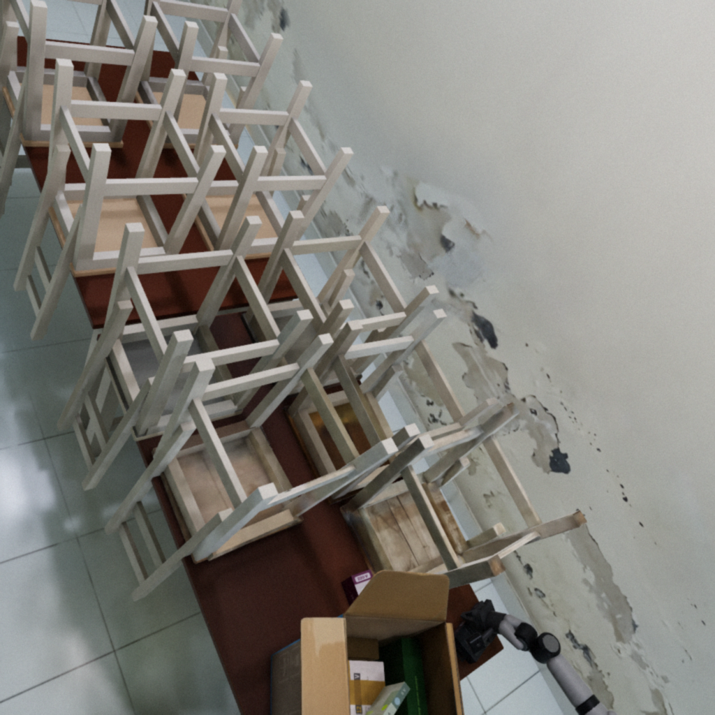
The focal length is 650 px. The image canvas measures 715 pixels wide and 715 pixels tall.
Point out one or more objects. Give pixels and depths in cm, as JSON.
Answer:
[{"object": "large brown cardboard box", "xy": [387, 616], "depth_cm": 135.9}, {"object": "wooden seat", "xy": [219, 467], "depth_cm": 144.7}]

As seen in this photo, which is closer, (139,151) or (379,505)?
(379,505)

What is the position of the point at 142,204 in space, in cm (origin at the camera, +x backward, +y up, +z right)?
(-218.5, 51.8, -72.7)

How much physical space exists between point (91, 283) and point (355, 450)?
3.295ft

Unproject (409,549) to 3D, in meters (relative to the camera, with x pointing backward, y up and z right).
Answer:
(-1.952, -0.578, 0.157)

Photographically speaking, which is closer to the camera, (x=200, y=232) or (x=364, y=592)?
(x=364, y=592)

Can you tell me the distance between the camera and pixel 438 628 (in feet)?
4.708

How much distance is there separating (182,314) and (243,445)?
0.496 m

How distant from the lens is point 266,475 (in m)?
1.872

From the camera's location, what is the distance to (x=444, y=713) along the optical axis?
4.464 ft

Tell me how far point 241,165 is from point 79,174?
0.616 m

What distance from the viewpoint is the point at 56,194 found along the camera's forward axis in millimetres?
2011

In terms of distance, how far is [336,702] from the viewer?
1205mm

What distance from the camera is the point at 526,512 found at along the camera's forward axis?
177.7 centimetres

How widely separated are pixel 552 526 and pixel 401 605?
539mm

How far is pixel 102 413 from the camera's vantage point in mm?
2174

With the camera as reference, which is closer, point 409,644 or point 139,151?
point 409,644

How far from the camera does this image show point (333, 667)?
4.060 ft
